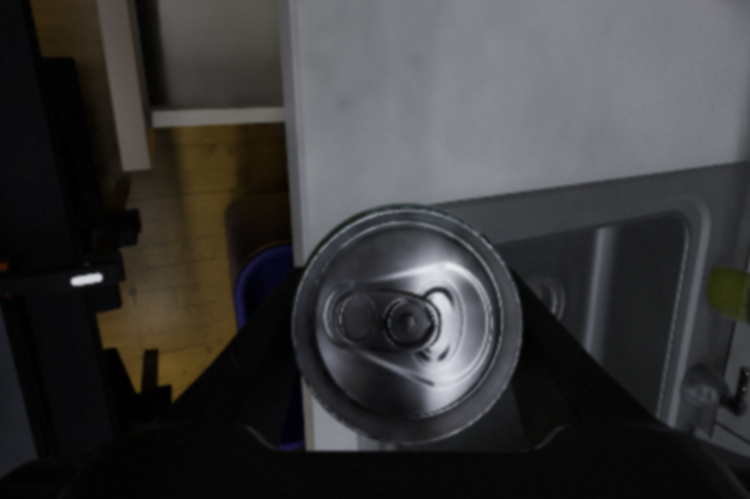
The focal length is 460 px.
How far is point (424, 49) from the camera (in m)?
0.36
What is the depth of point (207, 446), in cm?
2.8
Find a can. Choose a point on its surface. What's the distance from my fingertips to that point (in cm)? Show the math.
Where the fingertips would meet: at (394, 279), depth ≈ 14.2 cm
Can: at (441, 323), depth ≈ 10.6 cm
Forward = object depth - fingertip depth = 10.6 - 14.2 = -3.6 cm
Right of the fingertips ≈ 1.1 cm
Down from the fingertips ≈ 0.4 cm
Distance = √(forward² + right² + down²) = √((-3.6)² + 1.1² + 0.4²) = 3.8 cm
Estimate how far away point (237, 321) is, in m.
0.72
